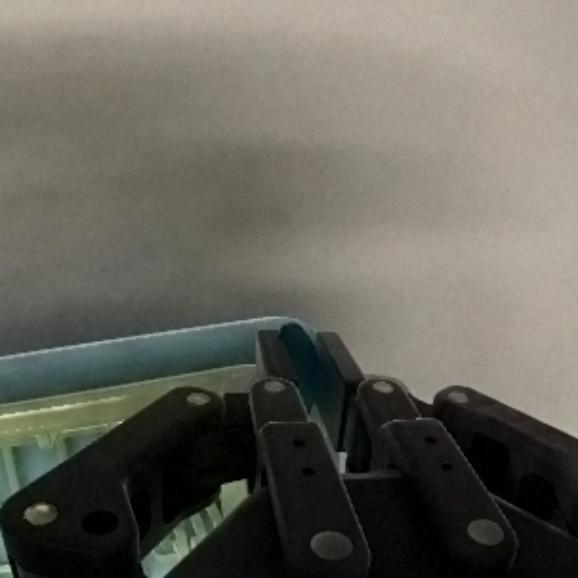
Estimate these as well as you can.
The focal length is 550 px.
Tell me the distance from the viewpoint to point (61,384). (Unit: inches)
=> 6.9 in
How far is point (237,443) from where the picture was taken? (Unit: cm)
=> 11.9 cm
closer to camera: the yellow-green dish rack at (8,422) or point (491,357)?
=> the yellow-green dish rack at (8,422)
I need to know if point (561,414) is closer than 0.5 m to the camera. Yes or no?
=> yes
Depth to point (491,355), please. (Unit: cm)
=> 36.1 cm
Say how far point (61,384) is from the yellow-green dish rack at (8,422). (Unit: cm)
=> 2.3 cm
